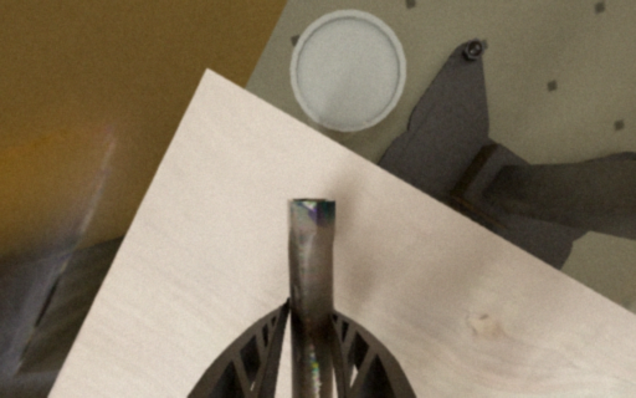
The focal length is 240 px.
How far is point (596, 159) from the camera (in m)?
0.848
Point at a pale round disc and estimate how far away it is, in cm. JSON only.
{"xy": [368, 70], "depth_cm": 49.8}
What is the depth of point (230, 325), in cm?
18.9
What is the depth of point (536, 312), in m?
0.188
